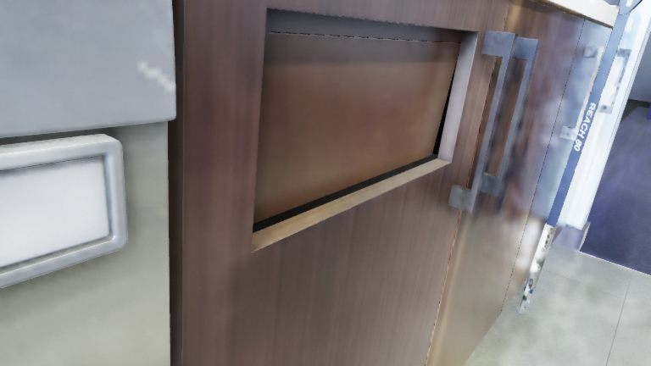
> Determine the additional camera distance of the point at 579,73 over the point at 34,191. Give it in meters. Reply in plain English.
0.923 m farther.
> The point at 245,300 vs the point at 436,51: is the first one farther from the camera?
no
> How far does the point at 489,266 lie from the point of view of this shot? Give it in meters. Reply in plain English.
0.923 m, roughly.
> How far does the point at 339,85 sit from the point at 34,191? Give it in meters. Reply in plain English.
roughly 0.244 m
